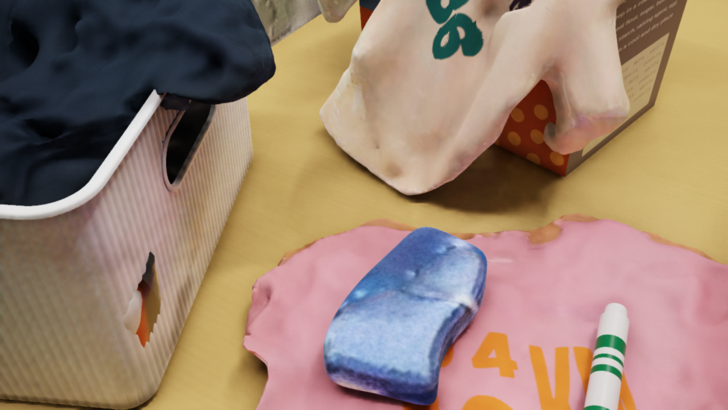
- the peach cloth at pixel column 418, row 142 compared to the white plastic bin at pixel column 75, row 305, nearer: white plastic bin
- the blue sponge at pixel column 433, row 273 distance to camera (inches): 16.8
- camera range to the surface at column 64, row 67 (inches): 15.4
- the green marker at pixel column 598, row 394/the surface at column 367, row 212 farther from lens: surface at column 367, row 212
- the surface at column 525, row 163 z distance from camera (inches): 23.2
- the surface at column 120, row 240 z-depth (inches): 13.6
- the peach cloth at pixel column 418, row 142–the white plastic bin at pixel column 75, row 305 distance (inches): 11.2
